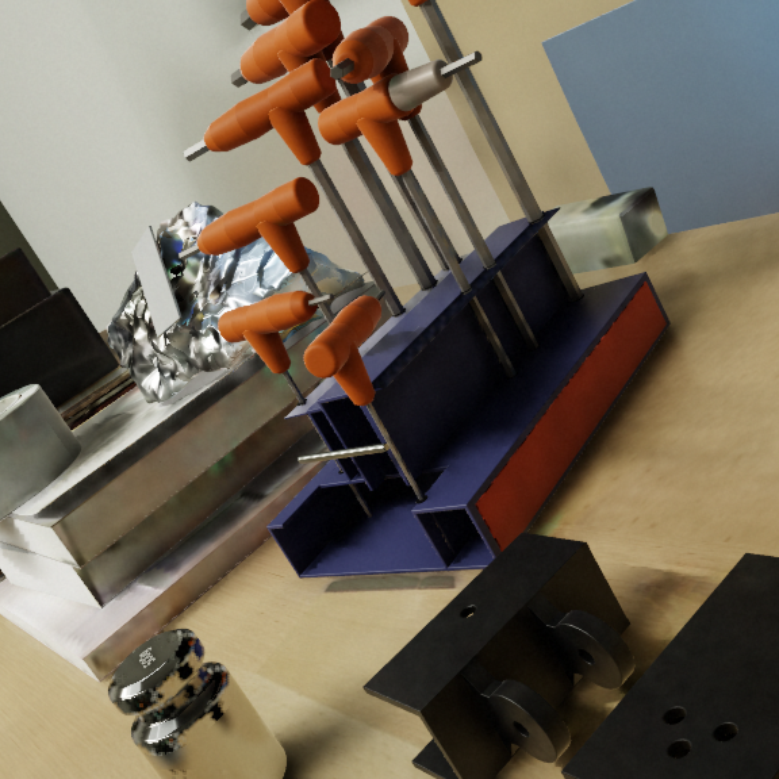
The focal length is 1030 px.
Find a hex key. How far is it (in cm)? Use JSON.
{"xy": [304, 41], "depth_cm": 48.3}
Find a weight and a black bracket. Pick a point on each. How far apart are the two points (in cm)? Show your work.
Weight: at (181, 716), depth ≈ 33.0 cm
Black bracket: at (515, 666), depth ≈ 30.2 cm
Offset in the image plane ≈ 10.6 cm
Depth offset = 33.0 - 30.2 = 2.8 cm
Straight-line distance = √(offset in the image plane² + depth offset²) = √(10.6² + 2.8²) = 11.0 cm
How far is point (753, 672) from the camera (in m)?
0.22
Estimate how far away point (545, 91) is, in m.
1.06
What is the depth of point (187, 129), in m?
1.72
